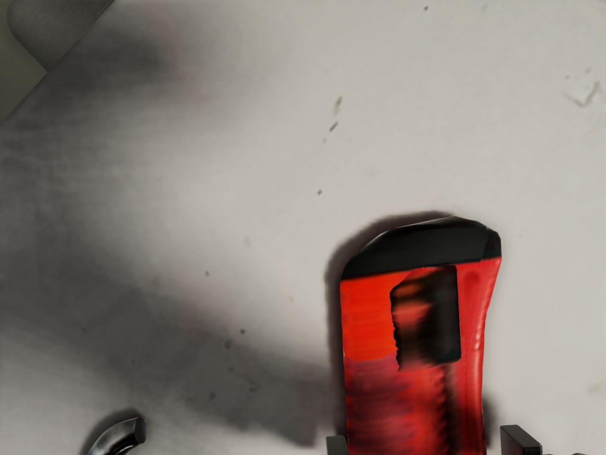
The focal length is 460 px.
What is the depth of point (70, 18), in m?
0.663
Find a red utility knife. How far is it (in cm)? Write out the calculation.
Pixel: (429, 375)
Edges: (342, 335), (484, 335)
Apparent size = 484 − 342 = 142 px
True size ≈ 5.5 cm
Distance from the camera = focal length × true size ÷ apparent size = 460 × 5.5 ÷ 142 = 17.8 cm
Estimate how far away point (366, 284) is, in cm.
18.2
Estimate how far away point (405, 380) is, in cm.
17.8
